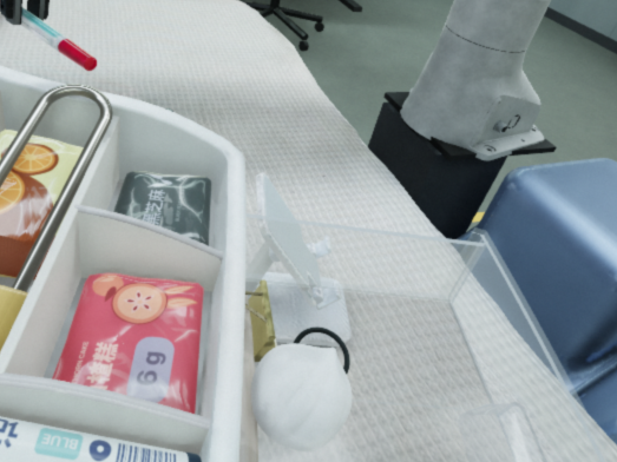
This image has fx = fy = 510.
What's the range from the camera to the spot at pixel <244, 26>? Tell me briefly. Maybe 87.5 centimeters.
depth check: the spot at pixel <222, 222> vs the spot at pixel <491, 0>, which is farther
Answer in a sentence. The spot at pixel <491, 0> sits farther back.
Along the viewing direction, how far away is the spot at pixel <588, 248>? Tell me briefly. 58.0 centimeters, roughly.
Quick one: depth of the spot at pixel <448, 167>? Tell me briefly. Approximately 71.9 centimeters.
